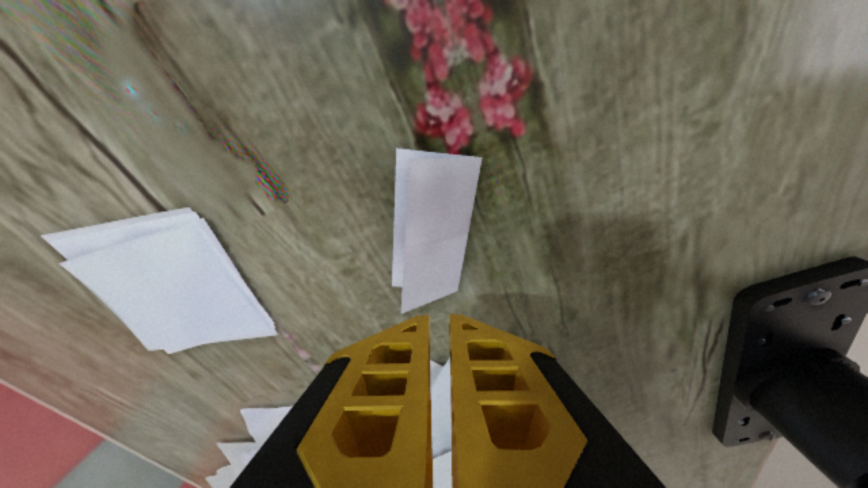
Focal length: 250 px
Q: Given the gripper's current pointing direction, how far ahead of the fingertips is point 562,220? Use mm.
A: roughly 61 millimetres
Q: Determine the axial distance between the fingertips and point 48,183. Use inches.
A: roughly 2.3 inches
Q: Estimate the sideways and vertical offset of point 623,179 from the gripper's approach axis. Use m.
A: 0.095 metres to the right, then 0.037 metres up
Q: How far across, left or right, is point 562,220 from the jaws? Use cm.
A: 6.9 centimetres to the right
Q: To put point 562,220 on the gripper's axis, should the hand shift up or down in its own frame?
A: up
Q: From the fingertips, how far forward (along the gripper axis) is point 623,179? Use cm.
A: roughly 6.2 centimetres
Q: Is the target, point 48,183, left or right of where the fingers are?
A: left
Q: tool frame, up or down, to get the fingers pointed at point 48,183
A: up
